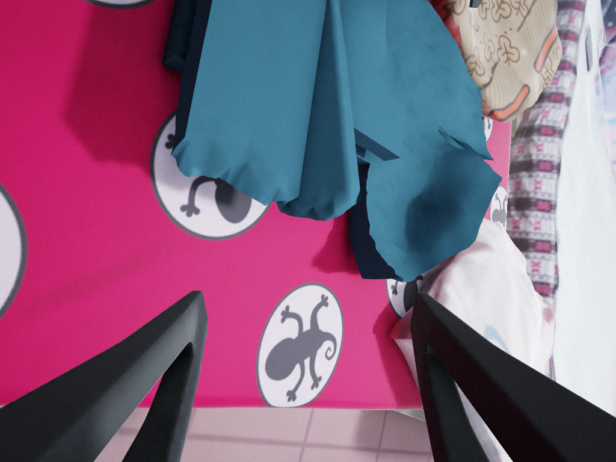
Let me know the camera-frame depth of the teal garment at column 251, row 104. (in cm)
Around 26.4 cm
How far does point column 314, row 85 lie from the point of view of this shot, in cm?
Around 30.7 cm
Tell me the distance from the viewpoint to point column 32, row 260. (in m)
Around 0.230 m
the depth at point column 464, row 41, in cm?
Around 59.0 cm
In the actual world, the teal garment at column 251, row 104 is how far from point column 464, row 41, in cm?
Around 47.1 cm
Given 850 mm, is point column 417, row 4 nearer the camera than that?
Yes
